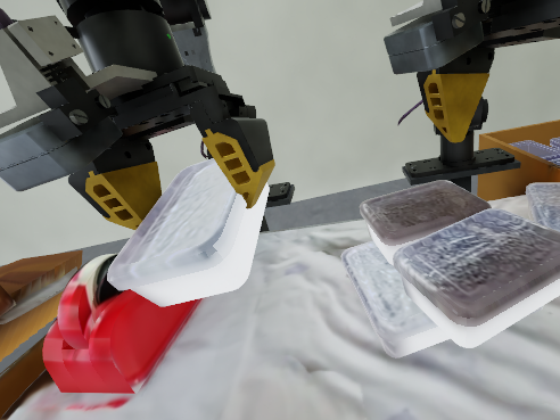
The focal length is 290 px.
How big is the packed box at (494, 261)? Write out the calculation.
Physical size: about 13.3 cm
Edges: (420, 308), (550, 228)
Size in the image = sqrt((550 - 420)^2 + (308 - 228)^2) = 153 px
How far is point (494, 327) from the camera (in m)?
0.215
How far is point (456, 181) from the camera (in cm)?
59.9
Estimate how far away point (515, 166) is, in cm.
56.3
